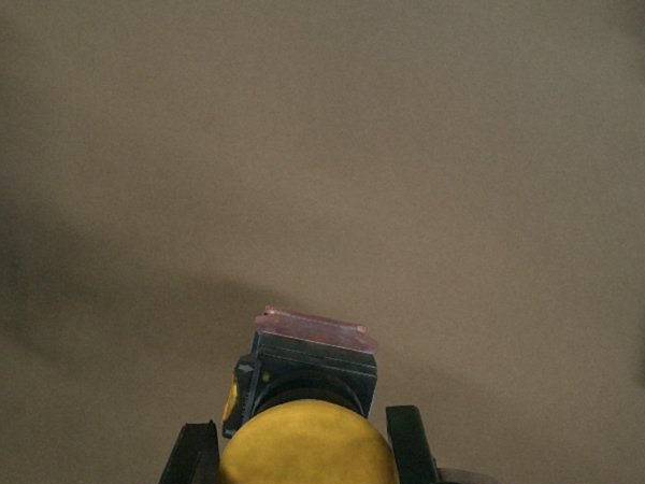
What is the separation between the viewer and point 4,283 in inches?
10.83

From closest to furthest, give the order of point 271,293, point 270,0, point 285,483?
1. point 285,483
2. point 270,0
3. point 271,293

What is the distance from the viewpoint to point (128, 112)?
0.26 m

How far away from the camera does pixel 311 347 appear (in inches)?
7.42

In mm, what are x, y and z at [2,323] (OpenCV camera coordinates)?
(-126, 32, 278)

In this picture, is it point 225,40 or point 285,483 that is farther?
point 225,40

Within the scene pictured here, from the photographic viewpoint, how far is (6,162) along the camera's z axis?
0.27m

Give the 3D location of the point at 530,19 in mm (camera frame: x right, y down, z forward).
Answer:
(74, -79, 251)

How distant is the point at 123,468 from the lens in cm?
28.9

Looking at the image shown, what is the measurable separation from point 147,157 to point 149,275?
0.05 metres

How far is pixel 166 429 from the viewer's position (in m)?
0.28

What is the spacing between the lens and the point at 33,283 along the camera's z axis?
275mm

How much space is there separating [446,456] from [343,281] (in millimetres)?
84

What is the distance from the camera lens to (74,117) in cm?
26.2

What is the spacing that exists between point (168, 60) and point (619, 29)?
0.534 ft

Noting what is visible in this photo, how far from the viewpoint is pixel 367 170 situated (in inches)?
10.35

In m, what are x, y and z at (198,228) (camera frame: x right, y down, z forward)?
(-0.047, -0.005, 0.269)

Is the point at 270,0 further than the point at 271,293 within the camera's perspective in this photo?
No

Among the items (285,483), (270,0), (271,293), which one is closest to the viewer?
(285,483)

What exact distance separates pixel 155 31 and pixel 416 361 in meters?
0.16

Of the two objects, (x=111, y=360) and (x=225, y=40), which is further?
(x=111, y=360)

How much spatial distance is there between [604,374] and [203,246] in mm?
164
